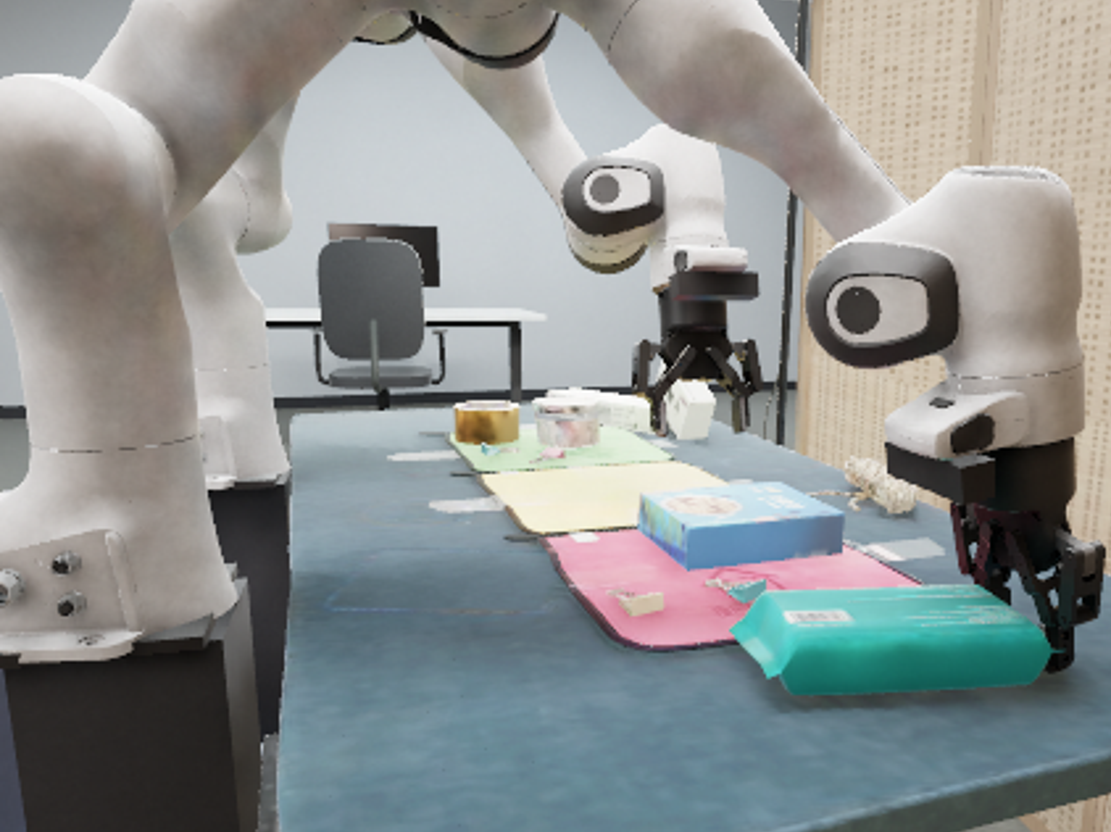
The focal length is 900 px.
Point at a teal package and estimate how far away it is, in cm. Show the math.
Pixel: (796, 622)
Edges: (740, 644), (1044, 635)
Span in the image = sqrt((1044 - 740)**2 + (644 - 635)**2) = 304 px
Actual span ~ 20.3 cm
Distance from the camera = focal length * actual span / span in the image = 900 * 20.3 / 304 = 60.1 cm
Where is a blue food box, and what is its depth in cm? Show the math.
Pixel: (677, 522)
Edges: (642, 533), (844, 516)
Span in the image = sqrt((844 - 642)**2 + (533 - 516)**2) = 203 px
Actual span ~ 20.3 cm
Distance from the camera = focal length * actual span / span in the image = 900 * 20.3 / 203 = 90.0 cm
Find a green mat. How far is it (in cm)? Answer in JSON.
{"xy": [614, 441], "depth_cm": 142.9}
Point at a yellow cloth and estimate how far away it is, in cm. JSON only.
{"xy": [609, 491], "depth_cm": 111.3}
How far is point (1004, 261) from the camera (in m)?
0.561
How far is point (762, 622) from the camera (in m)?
0.641
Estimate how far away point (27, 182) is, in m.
0.534
